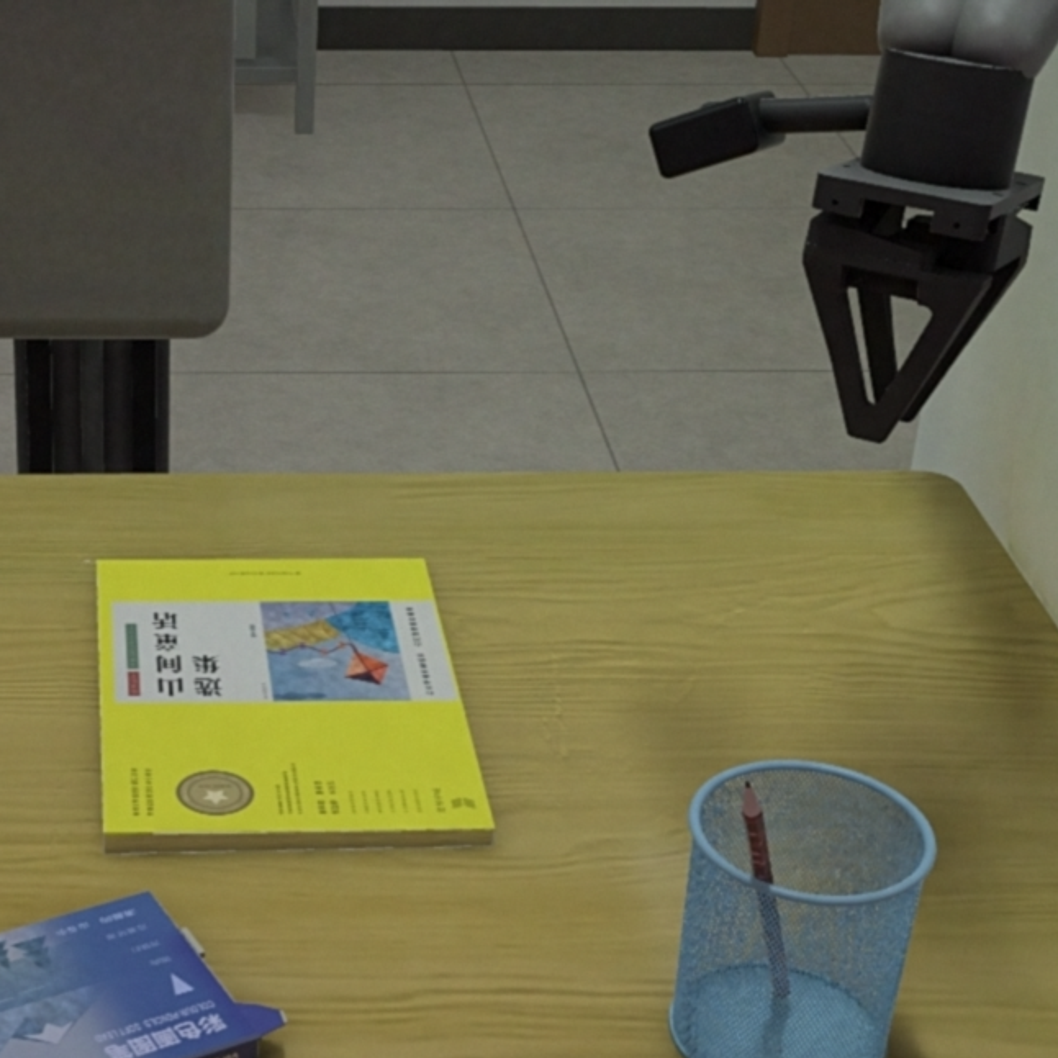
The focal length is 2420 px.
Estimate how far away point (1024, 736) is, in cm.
114.2
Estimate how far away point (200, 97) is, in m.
1.356
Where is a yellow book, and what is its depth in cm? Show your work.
Location: (349, 729)
Edges: (100, 707), (461, 700)
Apparent size = √((461 - 100)² + (707 - 700)²) = 361 px
Actual size ≈ 17.1 cm
Depth = focal length · actual size / apparent size = 2420 · 17.1 / 361 = 114.6 cm
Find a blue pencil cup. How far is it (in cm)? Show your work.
Location: (732, 1053)
Edges: (684, 907), (905, 961)
Apparent size = √((905 - 684)² + (961 - 907)²) = 228 px
Actual size ≈ 8.2 cm
Depth = focal length · actual size / apparent size = 2420 · 8.2 / 228 = 87.0 cm
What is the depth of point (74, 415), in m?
1.596
